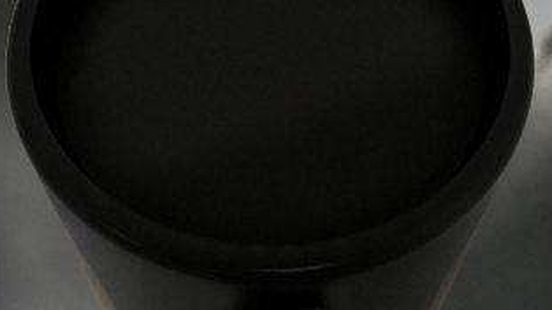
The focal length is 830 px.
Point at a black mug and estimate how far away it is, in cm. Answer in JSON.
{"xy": [266, 60], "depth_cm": 14.4}
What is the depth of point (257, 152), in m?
0.135
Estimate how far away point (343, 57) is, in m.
0.144
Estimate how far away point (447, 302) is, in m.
0.242
